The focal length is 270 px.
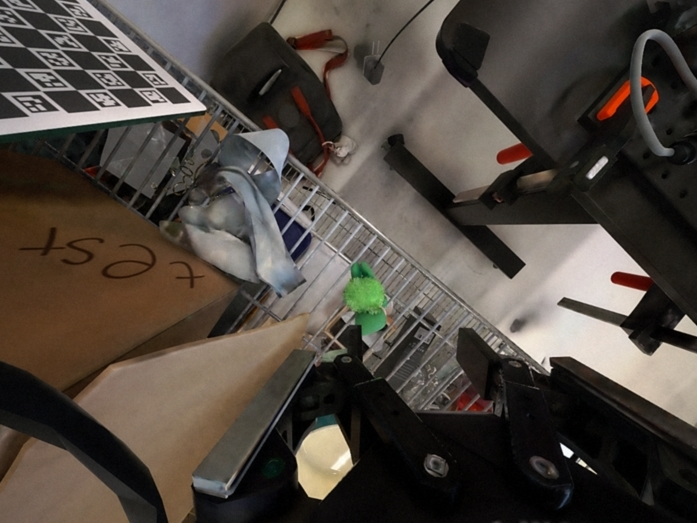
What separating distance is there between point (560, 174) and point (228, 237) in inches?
12.18

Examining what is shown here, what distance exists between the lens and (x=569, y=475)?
59 millimetres

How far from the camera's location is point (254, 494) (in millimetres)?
59

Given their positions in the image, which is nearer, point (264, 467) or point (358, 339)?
point (264, 467)

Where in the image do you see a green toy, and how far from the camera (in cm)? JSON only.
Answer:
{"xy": [367, 306], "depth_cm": 27.4}

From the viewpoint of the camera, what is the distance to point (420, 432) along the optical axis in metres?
0.07

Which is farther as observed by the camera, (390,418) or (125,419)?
(125,419)

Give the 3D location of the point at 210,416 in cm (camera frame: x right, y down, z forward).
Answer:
(-14.0, 15.8, 26.9)

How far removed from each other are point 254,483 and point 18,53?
0.30 metres

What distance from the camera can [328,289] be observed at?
727 millimetres

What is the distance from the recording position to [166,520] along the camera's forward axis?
0.06 m

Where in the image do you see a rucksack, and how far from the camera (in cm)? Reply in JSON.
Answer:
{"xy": [269, 80], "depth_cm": 78.8}

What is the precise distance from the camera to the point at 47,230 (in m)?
0.19

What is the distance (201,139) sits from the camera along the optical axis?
279 mm

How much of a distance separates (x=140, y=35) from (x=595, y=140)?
413mm

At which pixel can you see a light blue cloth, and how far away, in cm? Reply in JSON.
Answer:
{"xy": [260, 228], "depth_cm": 26.9}

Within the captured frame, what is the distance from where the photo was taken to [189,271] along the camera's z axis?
0.26 meters

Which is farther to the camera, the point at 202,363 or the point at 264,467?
the point at 202,363

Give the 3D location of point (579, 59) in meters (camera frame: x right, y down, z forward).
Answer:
(0.197, -0.170, 0.228)

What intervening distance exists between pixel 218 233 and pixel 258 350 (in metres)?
0.13
